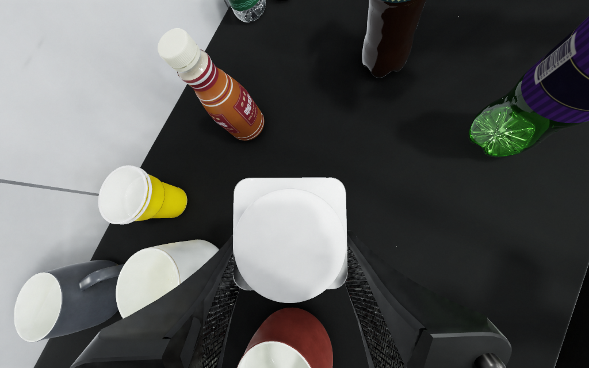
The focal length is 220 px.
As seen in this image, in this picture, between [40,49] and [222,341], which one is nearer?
[222,341]

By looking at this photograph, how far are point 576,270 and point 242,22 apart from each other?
0.580 metres

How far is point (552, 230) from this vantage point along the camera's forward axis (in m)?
0.238

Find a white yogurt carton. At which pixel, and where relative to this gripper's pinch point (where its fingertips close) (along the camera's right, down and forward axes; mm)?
(277, 233), offset (-4, -16, -46)

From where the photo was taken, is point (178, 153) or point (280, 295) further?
point (178, 153)

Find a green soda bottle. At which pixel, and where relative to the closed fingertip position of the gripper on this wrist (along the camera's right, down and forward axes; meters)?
[557, 104], offset (0.199, -0.093, 0.040)

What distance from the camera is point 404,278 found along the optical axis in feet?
0.253

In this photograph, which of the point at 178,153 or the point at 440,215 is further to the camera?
the point at 178,153

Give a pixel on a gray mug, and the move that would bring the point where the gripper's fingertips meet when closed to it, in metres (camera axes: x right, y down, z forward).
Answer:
[50, 298], offset (-0.346, 0.130, 0.187)

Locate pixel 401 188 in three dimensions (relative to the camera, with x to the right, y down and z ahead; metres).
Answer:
(0.138, 0.006, 0.282)

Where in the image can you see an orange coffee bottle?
(194, 72)

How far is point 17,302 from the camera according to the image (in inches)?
10.91

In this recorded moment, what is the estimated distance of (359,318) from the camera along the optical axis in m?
0.096

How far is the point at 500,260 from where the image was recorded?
0.243 metres

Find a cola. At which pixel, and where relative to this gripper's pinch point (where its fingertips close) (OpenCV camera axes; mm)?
(393, 52), offset (123, -196, 145)

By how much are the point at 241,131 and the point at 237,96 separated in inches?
2.25

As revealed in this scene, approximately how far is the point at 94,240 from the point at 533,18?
2.389 feet

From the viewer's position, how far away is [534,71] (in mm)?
174

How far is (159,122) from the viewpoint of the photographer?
38.9cm

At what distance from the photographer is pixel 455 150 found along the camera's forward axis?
10.88 inches

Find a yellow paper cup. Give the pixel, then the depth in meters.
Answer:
(163, 200), 0.297 meters

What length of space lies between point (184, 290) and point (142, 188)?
316 millimetres

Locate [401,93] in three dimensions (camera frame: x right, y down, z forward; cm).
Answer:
(15.1, -12.8, 30.8)
